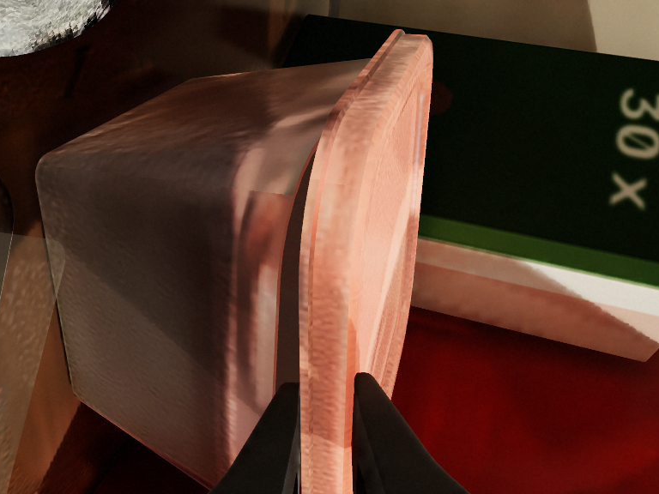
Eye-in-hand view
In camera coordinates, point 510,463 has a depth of 0.200 metres.
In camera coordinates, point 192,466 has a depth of 0.141 metres.
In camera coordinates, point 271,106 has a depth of 0.133 metres.
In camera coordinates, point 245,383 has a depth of 0.118 metres.
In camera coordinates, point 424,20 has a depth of 0.313 metres.
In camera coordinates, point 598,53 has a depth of 0.245 metres.
